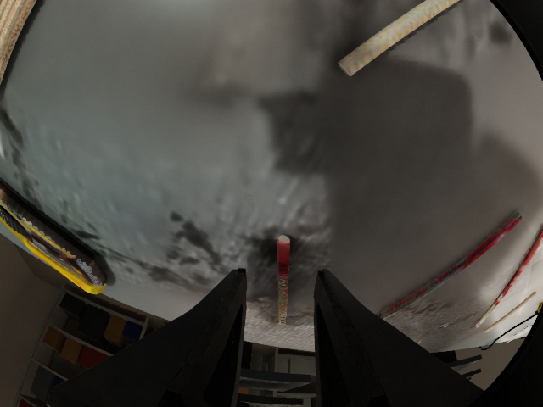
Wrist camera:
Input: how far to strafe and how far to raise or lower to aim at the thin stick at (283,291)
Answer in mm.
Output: Right 2 mm; down 18 mm
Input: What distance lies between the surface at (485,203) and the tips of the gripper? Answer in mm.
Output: About 101 mm
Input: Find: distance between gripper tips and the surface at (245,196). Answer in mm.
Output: About 39 mm
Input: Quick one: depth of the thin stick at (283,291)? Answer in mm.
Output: About 115 mm
